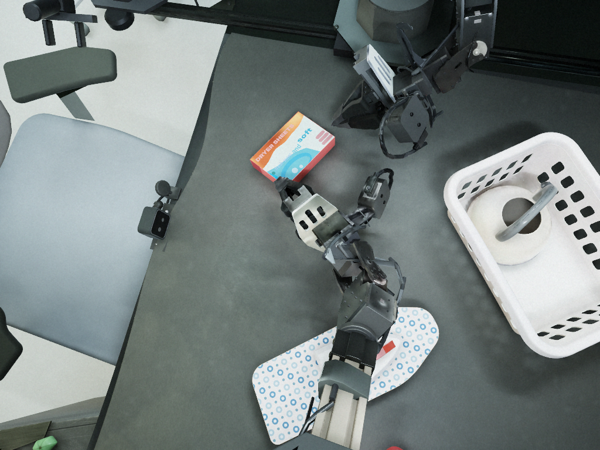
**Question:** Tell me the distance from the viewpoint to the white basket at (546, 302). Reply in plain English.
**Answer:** I'd say 63.2 cm.

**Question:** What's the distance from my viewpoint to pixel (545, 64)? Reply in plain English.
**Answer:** Roughly 72.5 cm.

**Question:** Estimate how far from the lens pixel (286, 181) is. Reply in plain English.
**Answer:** I'd estimate 63.2 cm.

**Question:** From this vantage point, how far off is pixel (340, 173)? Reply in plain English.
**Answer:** 71.7 cm or so.

